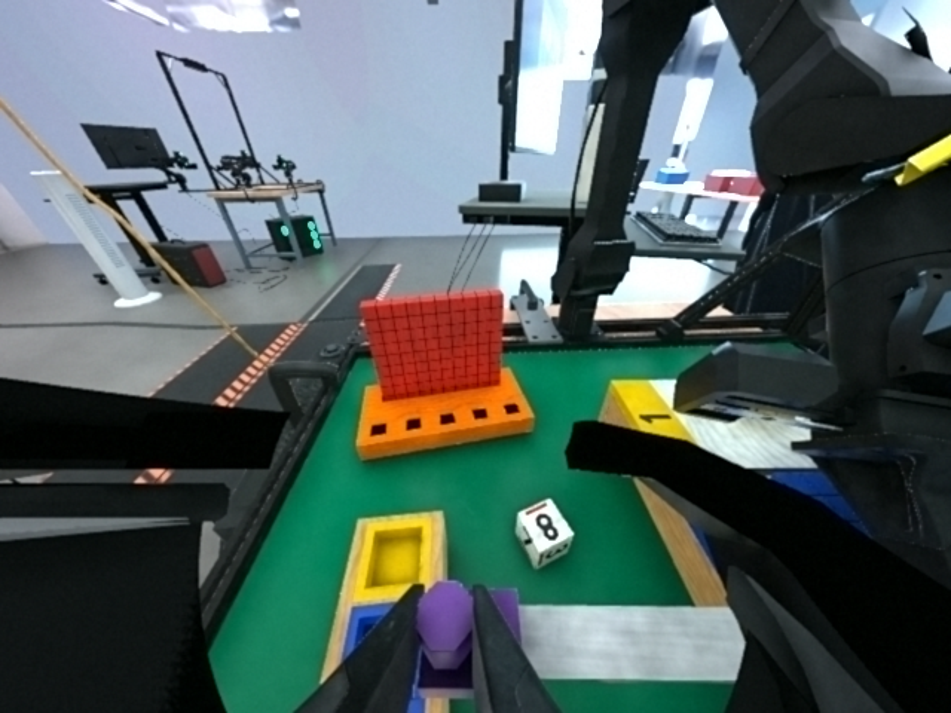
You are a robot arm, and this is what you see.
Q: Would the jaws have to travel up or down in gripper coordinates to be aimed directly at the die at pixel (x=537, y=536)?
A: down
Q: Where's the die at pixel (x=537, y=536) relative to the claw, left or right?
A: right
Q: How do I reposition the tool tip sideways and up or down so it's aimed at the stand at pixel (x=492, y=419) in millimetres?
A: 27 millimeters right / 20 millimeters up
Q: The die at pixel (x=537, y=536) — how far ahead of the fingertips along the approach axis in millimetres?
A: approximately 116 millimeters
